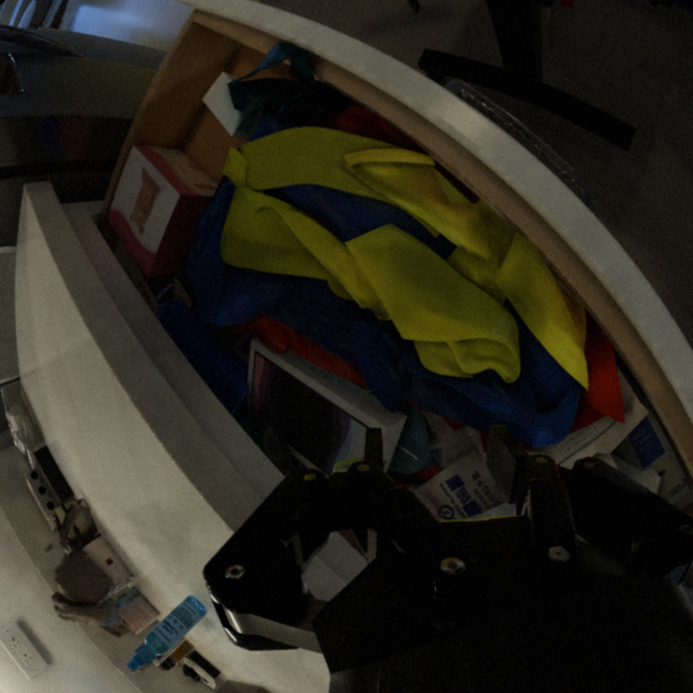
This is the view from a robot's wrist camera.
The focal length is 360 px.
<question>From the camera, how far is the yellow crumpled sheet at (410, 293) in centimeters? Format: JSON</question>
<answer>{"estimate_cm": 23.9}</answer>
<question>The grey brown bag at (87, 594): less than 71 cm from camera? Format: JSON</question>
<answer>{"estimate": true}</answer>
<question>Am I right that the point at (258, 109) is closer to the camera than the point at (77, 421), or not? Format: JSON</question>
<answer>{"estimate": true}</answer>
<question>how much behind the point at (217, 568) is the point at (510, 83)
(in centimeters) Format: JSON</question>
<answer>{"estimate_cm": 60.3}</answer>
